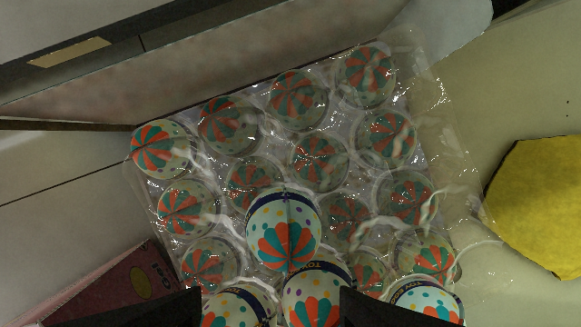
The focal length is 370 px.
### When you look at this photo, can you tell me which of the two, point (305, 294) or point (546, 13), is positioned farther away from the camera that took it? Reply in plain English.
Comparing point (305, 294) with point (546, 13), the object at greater depth is point (546, 13).

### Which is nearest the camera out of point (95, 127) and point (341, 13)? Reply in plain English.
Of point (95, 127) and point (341, 13), the camera is closer to point (341, 13).

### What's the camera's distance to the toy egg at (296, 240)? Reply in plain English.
The z-distance from the camera to the toy egg at (296, 240) is 20.3 cm.

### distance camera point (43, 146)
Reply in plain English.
The scene depth at point (43, 146) is 33.5 cm.

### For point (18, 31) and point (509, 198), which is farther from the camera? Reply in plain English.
Between point (509, 198) and point (18, 31), the one that lies farther from the camera is point (509, 198).

